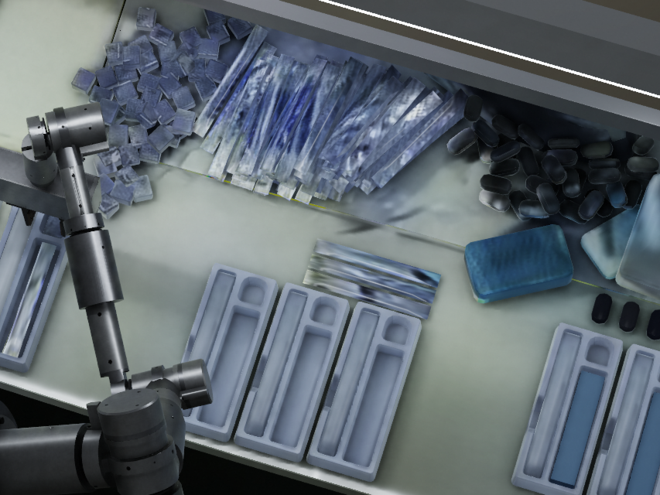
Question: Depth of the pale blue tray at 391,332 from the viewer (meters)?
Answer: 4.29

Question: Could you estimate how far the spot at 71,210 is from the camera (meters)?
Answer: 3.98

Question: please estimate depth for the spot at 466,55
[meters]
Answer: 3.97

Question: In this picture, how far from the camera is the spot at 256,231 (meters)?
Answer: 4.35

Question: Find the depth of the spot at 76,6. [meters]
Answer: 4.43

